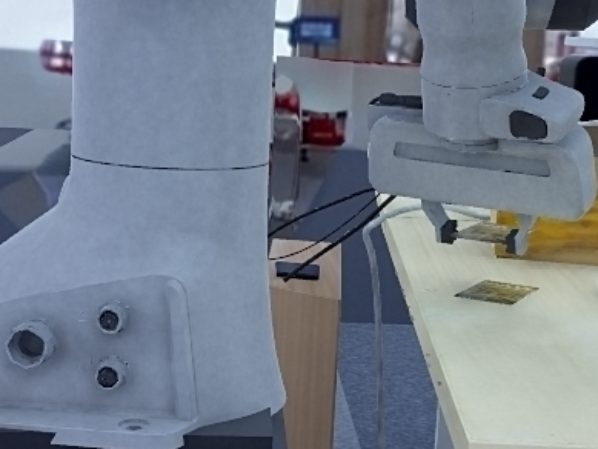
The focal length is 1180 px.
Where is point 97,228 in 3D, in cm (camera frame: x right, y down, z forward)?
(-10.6, 0.2, 62.9)

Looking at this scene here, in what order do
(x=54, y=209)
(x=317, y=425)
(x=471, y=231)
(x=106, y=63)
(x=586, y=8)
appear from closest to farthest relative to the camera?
(x=106, y=63) → (x=54, y=209) → (x=586, y=8) → (x=471, y=231) → (x=317, y=425)

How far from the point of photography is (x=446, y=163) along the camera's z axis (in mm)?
1009

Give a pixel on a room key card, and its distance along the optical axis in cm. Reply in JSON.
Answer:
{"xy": [491, 229], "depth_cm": 108.2}

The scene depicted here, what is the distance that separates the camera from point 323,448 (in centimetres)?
163.1

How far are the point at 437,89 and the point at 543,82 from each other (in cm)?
9.3

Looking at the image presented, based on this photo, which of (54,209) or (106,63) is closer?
(106,63)

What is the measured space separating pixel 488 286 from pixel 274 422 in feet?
1.41

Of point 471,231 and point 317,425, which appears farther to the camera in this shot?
point 317,425

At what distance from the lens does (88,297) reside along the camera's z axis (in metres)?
0.62

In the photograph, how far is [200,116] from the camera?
2.036 ft

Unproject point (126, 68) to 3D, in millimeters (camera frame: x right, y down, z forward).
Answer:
(-88, -80, 615)

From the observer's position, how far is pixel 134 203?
625 millimetres

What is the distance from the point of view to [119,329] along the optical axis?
0.61 meters

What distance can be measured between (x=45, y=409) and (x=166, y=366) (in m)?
0.07

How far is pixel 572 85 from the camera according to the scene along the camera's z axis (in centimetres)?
183.2

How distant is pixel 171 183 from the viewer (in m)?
0.62

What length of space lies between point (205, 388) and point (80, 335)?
71 mm
